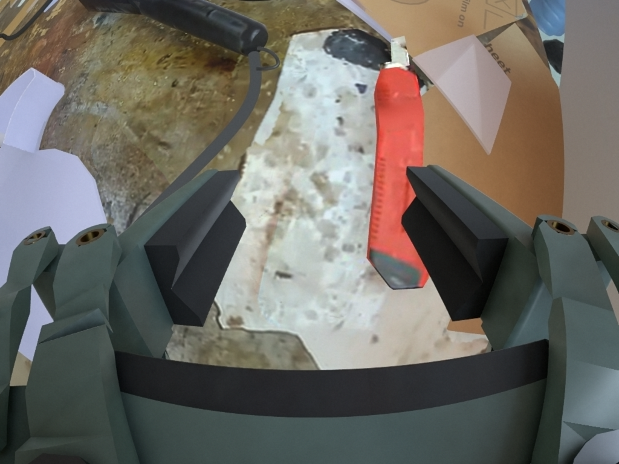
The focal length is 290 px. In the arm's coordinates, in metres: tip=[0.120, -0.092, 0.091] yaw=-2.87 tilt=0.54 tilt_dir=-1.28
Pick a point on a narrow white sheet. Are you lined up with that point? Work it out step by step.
Narrow white sheet: pixel (361, 15)
Going straight down, the gripper lands at: (323, 215)
Error right in the picture: about 0.036 m
Error up in the picture: about 0.161 m
Picture right, in the arm's axes = (cos(yaw), sin(yaw)) = (cos(-2.87), sin(-2.87)) = (-0.963, -0.268)
Picture up, in the arm's axes = (-sin(yaw), cos(yaw)) = (0.268, -0.963)
Move = error right * picture right + error up * picture up = 0.036 * (-0.963, -0.268) + 0.161 * (0.268, -0.963) = (0.008, -0.165) m
New position = tip + move = (0.120, -0.092) + (0.008, -0.165) = (0.128, -0.257) m
Length of the move = sqrt(0.008^2 + (-0.165)^2) = 0.165 m
Lined up (within 0.02 m)? 0.165 >= 0.02, so no
